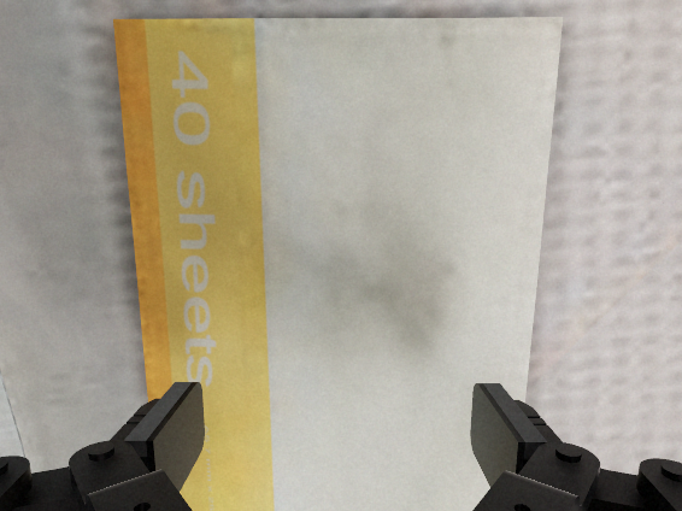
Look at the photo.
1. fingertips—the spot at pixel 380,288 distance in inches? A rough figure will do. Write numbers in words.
two inches
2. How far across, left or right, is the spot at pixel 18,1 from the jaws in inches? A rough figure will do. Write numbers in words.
four inches to the left
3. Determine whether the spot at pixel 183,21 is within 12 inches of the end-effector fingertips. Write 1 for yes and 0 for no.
1
